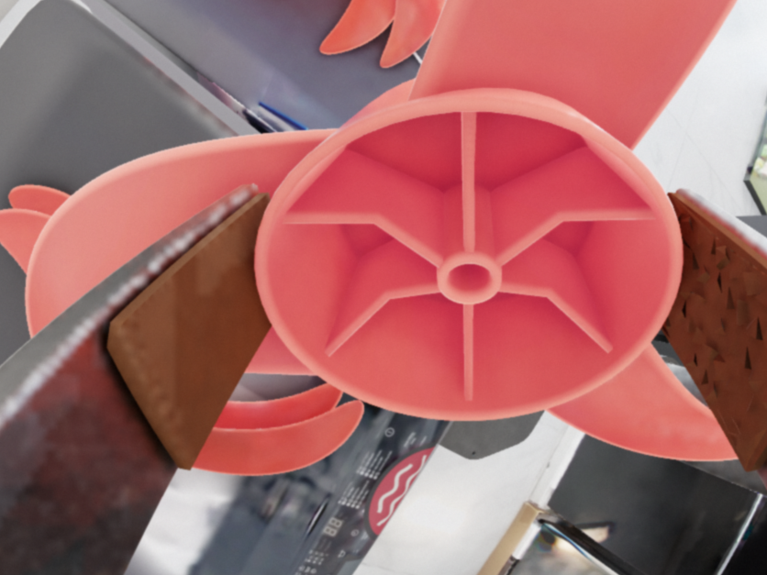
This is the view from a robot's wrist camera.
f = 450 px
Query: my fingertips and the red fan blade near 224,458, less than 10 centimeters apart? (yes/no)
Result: no
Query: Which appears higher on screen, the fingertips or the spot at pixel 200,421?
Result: the fingertips
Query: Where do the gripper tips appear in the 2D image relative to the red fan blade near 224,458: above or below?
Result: above
